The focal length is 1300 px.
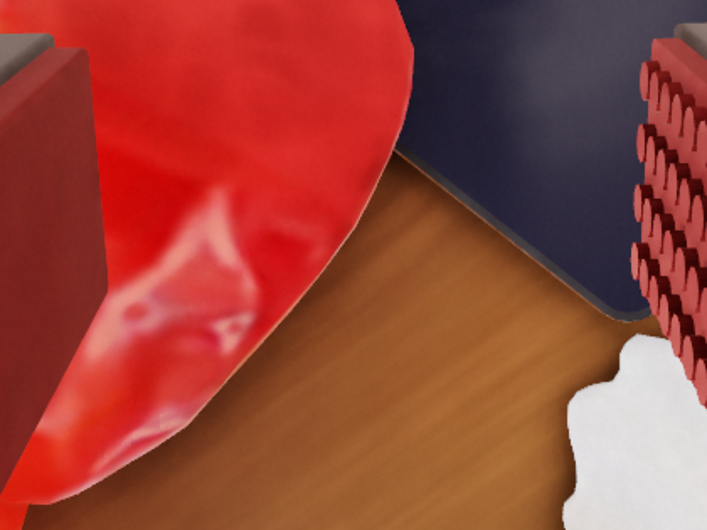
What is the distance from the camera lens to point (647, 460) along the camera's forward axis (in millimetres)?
276

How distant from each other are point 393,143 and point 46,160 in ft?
0.520

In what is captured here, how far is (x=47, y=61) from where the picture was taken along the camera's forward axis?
9.9 cm

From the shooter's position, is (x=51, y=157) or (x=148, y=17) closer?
(x=51, y=157)

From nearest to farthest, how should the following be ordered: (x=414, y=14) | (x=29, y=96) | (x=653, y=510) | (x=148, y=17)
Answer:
(x=29, y=96) < (x=148, y=17) < (x=414, y=14) < (x=653, y=510)

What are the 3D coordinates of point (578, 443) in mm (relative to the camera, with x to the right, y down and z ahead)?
(48, 38, 279)

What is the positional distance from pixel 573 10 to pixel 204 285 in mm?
90

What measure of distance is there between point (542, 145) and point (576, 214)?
1.6 cm

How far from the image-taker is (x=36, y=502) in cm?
26.1

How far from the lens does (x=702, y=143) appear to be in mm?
84

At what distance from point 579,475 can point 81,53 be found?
20.2cm

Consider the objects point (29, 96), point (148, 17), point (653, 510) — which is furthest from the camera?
point (653, 510)

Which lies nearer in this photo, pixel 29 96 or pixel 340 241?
pixel 29 96

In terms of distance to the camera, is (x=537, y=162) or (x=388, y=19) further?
(x=537, y=162)

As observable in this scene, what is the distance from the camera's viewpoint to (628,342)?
276mm

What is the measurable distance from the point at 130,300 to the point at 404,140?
63 mm

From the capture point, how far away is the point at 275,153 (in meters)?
0.239

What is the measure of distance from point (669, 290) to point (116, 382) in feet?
0.549

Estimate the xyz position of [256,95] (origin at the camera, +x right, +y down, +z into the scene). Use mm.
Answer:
(-18, -31, 236)

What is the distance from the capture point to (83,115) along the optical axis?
103 mm

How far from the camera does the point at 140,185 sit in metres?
0.238

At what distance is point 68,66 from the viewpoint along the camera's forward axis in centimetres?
9.8

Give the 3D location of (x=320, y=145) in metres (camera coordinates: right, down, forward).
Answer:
(-0.006, -0.022, 0.239)
